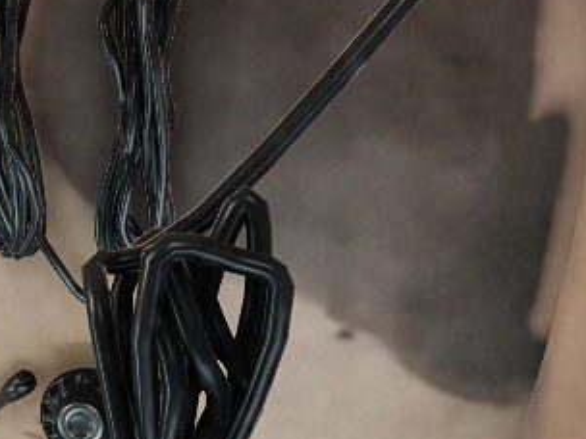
How far apart are the bundled black cable seen at 184,291 and the point at 27,68 in real space, point to point? No need to be exact.
16 cm.
How far apart are the point at 141,214 and the point at 257,14 in real space, point to point? No need to be exact.
8 cm.
How far apart are the point at 567,291 and the point at 579,235 in real space, point to point? No need to be exact.
2 cm.
How far apart are the point at 147,39 and the point at 14,409 in real space, point to point? No need to be exact.
18 cm.
Estimate depth: the bundled black cable seen at 184,291. No need to be exact.
8 cm.
